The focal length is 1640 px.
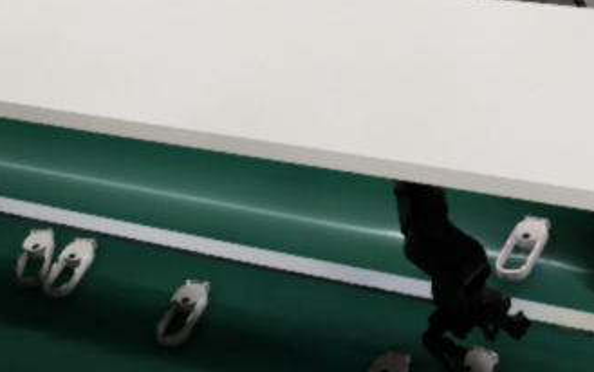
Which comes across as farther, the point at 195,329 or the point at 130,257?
the point at 130,257

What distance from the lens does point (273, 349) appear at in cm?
259.8

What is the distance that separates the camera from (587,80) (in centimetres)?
200.5

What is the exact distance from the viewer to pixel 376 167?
1956mm

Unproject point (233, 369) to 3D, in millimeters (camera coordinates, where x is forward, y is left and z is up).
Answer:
(2577, 99, -288)

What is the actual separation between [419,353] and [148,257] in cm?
55.6

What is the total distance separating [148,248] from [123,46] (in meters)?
0.668

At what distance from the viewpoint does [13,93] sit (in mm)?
2221

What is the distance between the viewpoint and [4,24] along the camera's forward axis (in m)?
2.379

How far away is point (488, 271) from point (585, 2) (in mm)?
417

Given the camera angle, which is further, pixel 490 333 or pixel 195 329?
pixel 195 329

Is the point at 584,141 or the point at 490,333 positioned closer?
the point at 584,141

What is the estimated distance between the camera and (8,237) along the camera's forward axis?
2.961 meters

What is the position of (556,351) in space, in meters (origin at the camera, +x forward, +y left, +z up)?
(2.487, -0.388, -0.247)

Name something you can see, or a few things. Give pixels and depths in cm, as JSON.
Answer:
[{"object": "white belt strip", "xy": [320, 268], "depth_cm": 272.1}]

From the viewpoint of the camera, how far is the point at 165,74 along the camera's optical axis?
7.177 feet

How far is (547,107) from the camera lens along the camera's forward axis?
1975 mm

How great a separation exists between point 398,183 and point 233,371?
0.416m
